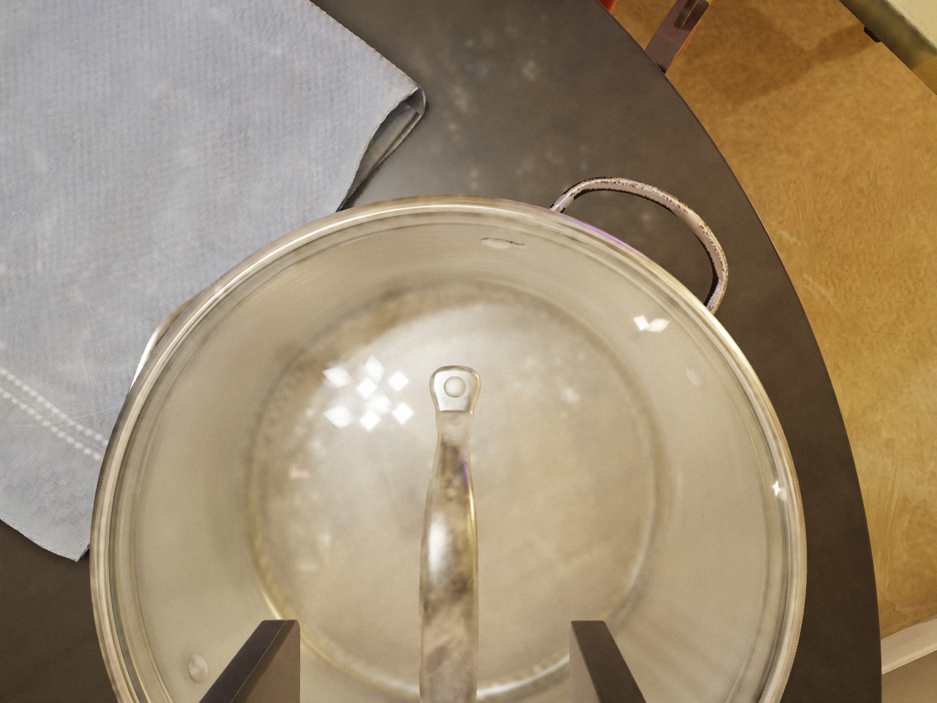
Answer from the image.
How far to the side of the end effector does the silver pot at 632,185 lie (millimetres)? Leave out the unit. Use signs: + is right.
73
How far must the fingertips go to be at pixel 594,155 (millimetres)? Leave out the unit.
282
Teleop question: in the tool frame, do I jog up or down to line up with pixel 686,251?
up
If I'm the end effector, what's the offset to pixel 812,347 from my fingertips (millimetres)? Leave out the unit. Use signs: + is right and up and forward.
208, 72, 196
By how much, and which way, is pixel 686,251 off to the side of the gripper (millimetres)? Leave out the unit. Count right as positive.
135
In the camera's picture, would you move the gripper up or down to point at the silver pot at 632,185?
up
